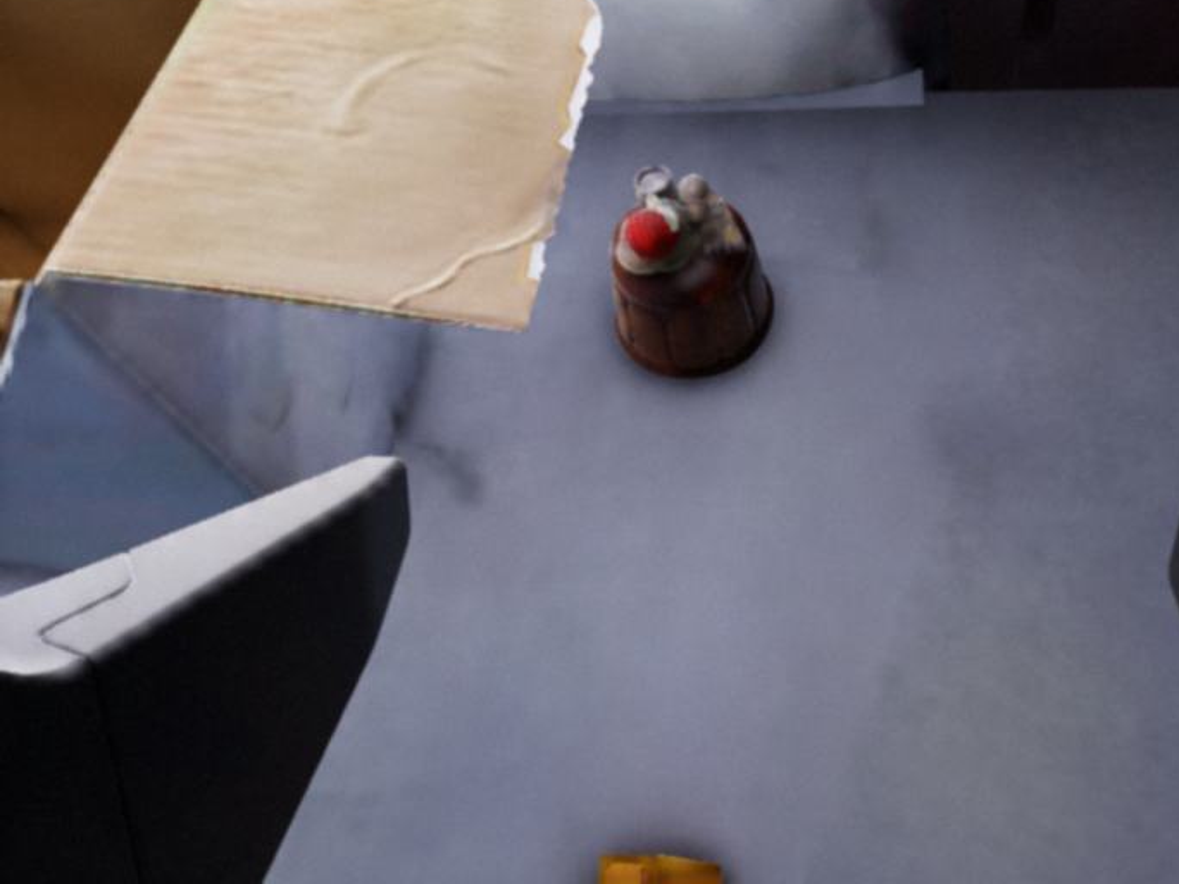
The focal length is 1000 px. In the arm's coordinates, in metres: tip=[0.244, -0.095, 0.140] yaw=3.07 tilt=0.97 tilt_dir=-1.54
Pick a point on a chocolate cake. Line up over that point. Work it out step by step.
Chocolate cake: pixel (695, 281)
Spot straight below the gripper: (821, 844)
Offset right in the picture: about -0.038 m
Offset up in the picture: about 0.171 m
Picture right, in the arm's axes = (cos(yaw), sin(yaw)) = (cos(3.07), sin(3.07)) = (-0.997, 0.072)
Picture up, in the arm's axes = (-sin(yaw), cos(yaw)) = (-0.072, -0.997)
Move = offset right * picture right + offset up * picture up = -0.038 * (-0.997, 0.072) + 0.171 * (-0.072, -0.997) = (0.026, -0.173) m
New position = tip + move = (0.244, -0.095) + (0.026, -0.173) = (0.270, -0.268) m
Distance to move = sqrt(0.026^2 + (-0.173)^2) = 0.175 m
Lined up already (within 0.02 m)? 0.175 >= 0.02, so no
